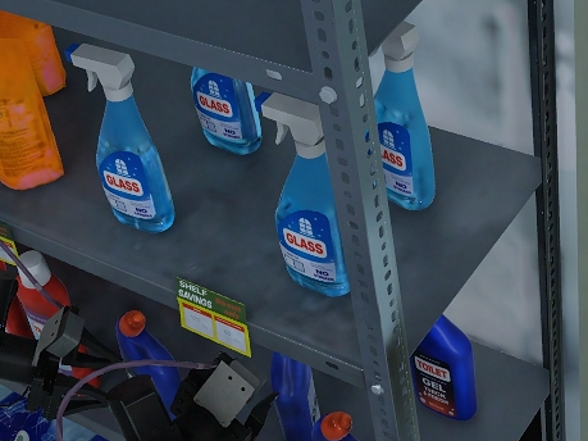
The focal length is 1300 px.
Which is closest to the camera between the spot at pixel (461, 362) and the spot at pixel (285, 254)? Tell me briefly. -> That would be the spot at pixel (285, 254).
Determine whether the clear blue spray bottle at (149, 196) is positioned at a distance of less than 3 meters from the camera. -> yes
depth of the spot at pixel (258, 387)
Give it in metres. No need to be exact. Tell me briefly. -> The camera is 1.5 meters from the spot at pixel (258, 387).
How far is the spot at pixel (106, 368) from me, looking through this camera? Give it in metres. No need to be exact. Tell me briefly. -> Roughly 1.4 meters from the viewpoint.
